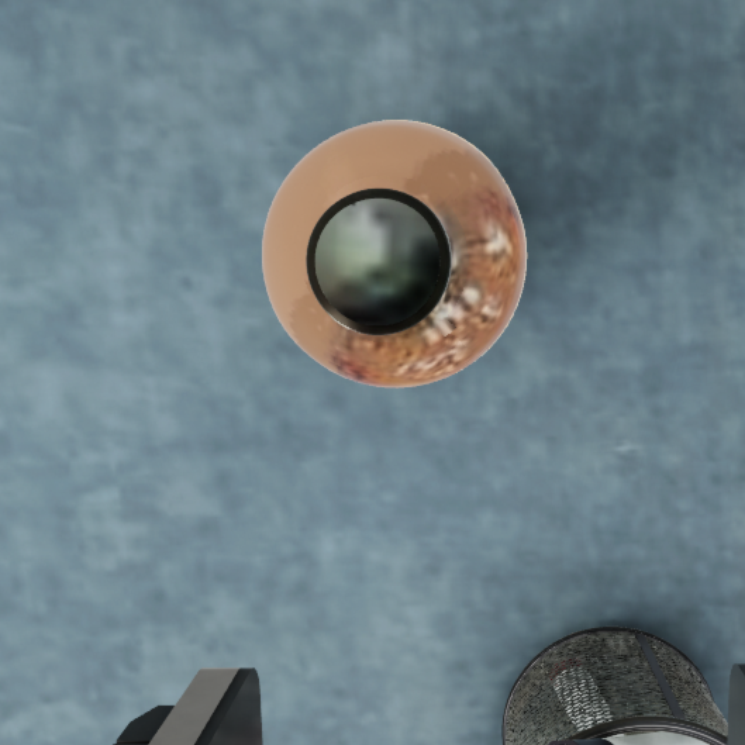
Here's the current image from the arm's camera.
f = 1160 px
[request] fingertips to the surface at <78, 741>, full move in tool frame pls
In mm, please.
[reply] Left by 160mm, then down by 131mm, then forward by 283mm.
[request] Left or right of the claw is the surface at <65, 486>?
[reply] Left.
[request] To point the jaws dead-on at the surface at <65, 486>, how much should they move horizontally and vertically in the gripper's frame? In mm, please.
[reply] Left by 159mm, then down by 28mm.
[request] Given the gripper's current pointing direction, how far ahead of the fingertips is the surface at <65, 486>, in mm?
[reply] 283mm.
